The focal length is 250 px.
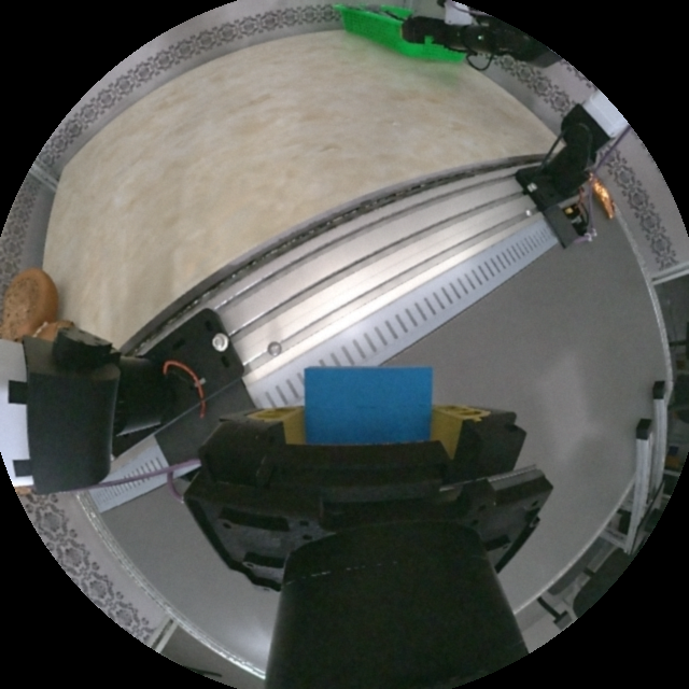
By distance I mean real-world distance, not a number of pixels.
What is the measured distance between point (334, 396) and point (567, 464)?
33.6cm

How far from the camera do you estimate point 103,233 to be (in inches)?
8.17

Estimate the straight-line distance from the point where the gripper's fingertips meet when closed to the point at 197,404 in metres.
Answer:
0.145

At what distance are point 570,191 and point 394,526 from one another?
1.527 ft

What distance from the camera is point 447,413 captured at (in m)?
0.100

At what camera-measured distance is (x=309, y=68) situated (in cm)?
25.4

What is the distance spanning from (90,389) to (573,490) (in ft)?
1.641

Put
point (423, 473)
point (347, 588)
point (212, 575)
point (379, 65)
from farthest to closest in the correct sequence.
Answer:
point (379, 65) → point (212, 575) → point (423, 473) → point (347, 588)

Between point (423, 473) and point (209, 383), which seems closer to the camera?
point (423, 473)

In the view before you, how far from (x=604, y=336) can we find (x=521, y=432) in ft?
1.191

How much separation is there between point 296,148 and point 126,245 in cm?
24.2

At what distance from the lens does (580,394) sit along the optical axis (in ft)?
0.701

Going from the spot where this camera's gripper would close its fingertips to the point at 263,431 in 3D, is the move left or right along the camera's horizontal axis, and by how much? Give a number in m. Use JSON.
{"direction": "left", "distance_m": 0.036}

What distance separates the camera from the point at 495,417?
8.1 centimetres

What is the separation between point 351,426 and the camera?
0.384ft

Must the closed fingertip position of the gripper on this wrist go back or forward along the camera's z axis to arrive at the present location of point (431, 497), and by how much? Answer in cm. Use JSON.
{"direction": "back", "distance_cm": 9.2}

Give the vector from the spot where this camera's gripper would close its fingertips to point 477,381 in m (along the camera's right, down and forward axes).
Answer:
(0.113, -0.006, 0.069)

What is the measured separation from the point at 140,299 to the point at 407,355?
0.921 feet

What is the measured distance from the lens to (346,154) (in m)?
0.227

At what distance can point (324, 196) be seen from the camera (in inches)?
8.63

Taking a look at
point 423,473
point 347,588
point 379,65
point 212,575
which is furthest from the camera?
point 379,65

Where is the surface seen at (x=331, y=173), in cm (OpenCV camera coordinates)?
(-1.4, -18.3, 22.3)

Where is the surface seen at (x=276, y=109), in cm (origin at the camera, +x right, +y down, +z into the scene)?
(-9.9, -34.0, 23.5)

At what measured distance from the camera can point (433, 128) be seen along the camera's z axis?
0.787 ft

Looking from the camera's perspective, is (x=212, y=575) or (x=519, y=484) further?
(x=212, y=575)

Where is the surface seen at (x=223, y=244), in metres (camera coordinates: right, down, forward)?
(-0.119, -0.098, 0.210)

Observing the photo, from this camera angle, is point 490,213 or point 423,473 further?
point 490,213
